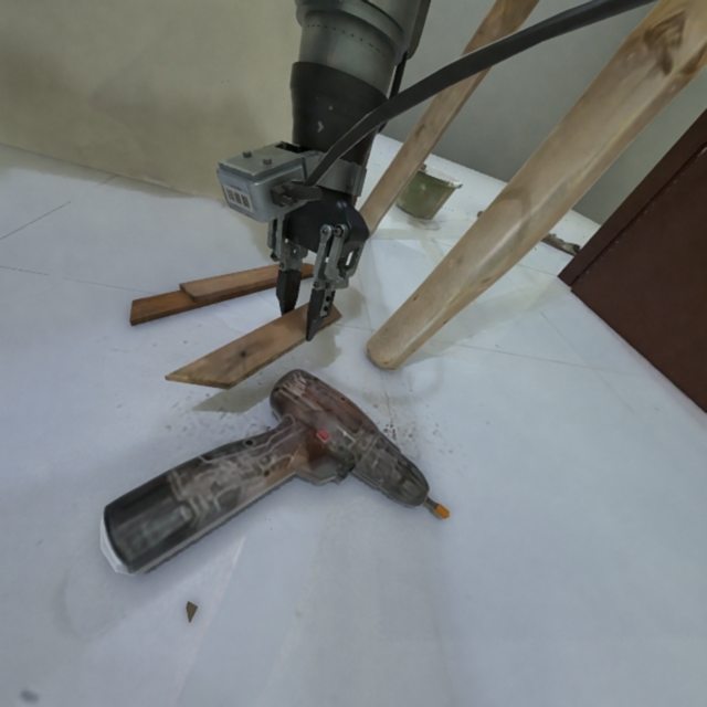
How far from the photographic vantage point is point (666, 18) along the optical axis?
197 millimetres

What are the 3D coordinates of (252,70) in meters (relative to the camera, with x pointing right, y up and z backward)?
(-0.178, 0.498, -0.486)

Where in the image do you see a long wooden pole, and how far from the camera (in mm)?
(651, 59), 204 mm

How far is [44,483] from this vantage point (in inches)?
7.96

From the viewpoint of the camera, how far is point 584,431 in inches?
16.98

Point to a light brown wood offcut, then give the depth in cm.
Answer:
(230,365), 23.8 cm

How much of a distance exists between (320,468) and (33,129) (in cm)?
81.1

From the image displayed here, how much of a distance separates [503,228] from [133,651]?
16.60 inches

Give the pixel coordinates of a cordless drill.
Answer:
(220, 485)

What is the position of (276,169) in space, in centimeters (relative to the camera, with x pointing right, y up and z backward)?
(-4.7, 11.2, -16.8)

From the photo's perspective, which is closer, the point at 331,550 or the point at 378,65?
the point at 378,65

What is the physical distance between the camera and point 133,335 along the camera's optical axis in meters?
0.312

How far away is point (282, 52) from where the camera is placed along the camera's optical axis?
0.475 metres

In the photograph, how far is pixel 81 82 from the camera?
0.477 metres

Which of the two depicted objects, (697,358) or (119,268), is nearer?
(119,268)

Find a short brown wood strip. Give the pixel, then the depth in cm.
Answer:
(204, 285), 37.9 cm

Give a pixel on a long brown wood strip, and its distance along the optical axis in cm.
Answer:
(180, 302), 35.6 cm

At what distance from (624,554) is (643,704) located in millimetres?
124

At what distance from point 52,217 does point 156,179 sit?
0.237m

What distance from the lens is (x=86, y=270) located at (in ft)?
1.181

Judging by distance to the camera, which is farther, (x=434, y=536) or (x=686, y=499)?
(x=686, y=499)

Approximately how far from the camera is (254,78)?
494 mm
